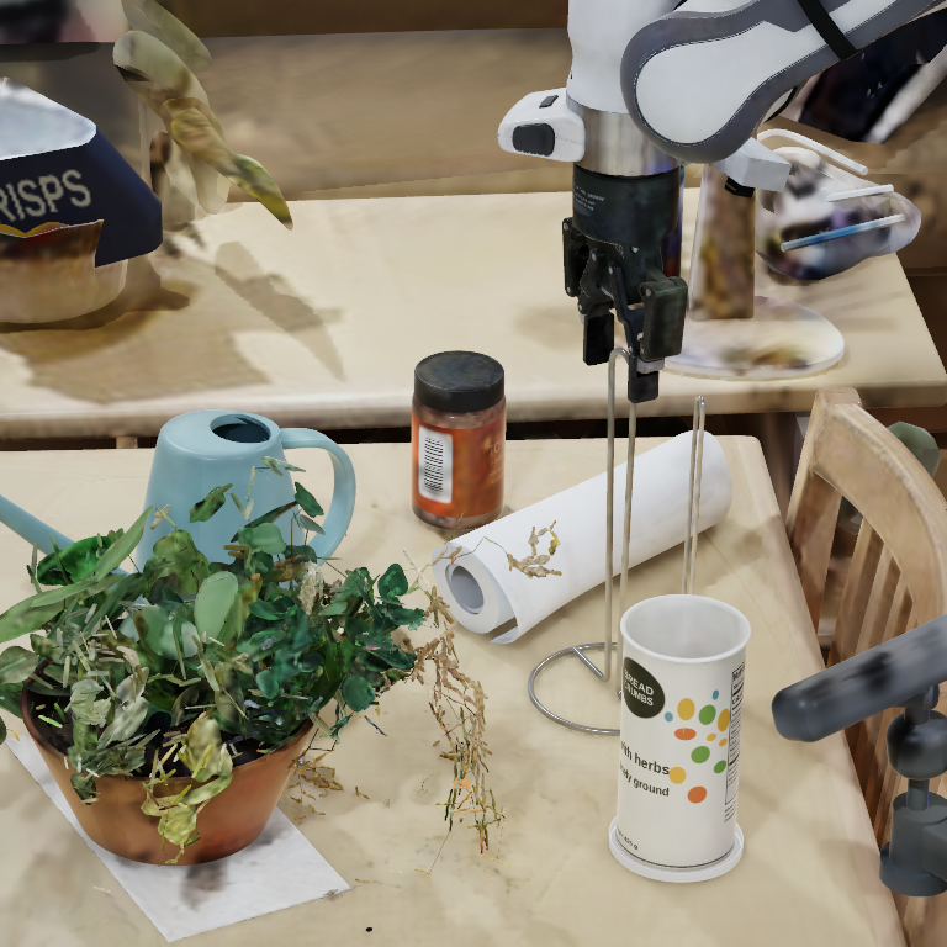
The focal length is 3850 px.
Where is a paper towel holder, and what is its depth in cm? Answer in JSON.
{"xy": [610, 408], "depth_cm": 278.7}
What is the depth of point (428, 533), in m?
3.092
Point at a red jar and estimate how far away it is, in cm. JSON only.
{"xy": [439, 495], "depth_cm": 307.8}
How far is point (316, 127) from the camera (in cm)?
459.1
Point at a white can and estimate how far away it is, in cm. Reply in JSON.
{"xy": [701, 754], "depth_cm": 262.3}
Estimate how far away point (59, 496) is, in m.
3.137
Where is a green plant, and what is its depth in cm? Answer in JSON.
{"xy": [163, 687], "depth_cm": 260.3}
